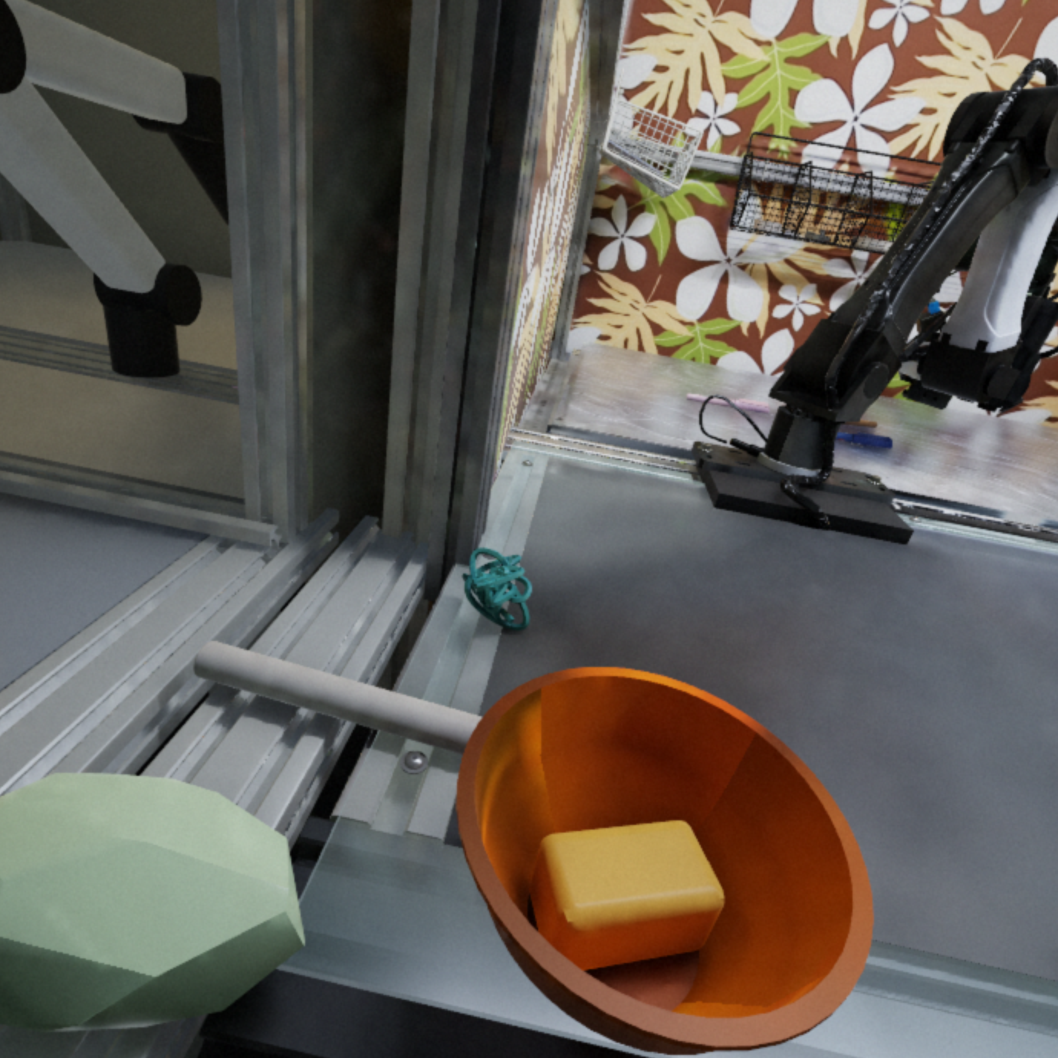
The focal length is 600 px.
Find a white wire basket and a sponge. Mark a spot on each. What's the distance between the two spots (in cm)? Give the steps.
White wire basket: pixel (666, 184), depth ≈ 97.8 cm
Sponge: pixel (600, 913), depth ≈ 17.5 cm
Gap in the image plane ≈ 70.1 cm
Depth gap = 97.8 − 17.5 = 80.3 cm
Straight-line distance = √(gap in the image plane² + depth gap²) = √(70.1² + 80.3²) = 106.6 cm
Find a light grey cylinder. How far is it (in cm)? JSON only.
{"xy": [425, 722], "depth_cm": 25.2}
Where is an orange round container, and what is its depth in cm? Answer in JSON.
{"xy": [799, 965], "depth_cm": 16.1}
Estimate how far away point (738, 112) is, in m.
1.151
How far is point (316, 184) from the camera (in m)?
0.339
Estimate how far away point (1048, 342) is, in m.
1.253
